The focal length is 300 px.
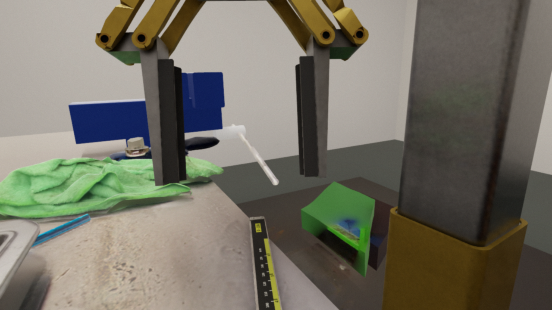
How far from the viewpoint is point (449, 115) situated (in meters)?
0.43

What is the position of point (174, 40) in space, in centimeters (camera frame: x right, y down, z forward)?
(-6.2, -6.9, 18.3)

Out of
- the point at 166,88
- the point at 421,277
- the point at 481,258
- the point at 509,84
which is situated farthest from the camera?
the point at 421,277

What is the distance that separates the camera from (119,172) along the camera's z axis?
38.0cm

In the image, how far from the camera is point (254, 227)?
284 mm

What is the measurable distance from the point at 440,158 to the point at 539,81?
159 millimetres

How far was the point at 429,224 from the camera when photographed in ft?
1.59

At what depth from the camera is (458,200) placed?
43.9 cm

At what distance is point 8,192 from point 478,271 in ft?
1.96

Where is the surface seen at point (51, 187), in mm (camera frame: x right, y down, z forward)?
(-260, 37, 350)

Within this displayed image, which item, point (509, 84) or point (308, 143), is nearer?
point (308, 143)

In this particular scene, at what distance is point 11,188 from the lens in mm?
331

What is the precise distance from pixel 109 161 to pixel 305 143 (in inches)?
14.25

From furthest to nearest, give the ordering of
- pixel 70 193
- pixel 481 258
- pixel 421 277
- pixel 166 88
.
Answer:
pixel 421 277 > pixel 481 258 > pixel 70 193 > pixel 166 88

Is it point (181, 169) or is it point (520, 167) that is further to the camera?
point (520, 167)

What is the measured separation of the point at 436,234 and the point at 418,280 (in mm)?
99

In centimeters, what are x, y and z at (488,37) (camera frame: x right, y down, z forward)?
(26.4, -14.6, 37.5)

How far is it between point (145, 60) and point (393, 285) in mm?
565

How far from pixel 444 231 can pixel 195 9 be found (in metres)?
0.46

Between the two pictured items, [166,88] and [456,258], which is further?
[456,258]

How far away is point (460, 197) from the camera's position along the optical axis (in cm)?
43.5

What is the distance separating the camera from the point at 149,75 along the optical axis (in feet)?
0.53

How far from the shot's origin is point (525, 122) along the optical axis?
0.42 metres
